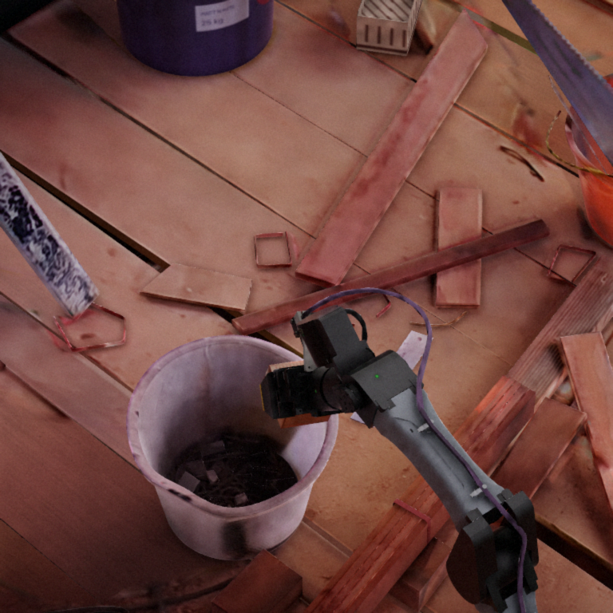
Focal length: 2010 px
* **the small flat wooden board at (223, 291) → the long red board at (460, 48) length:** 0.7 m.
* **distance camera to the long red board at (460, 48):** 3.5 m.
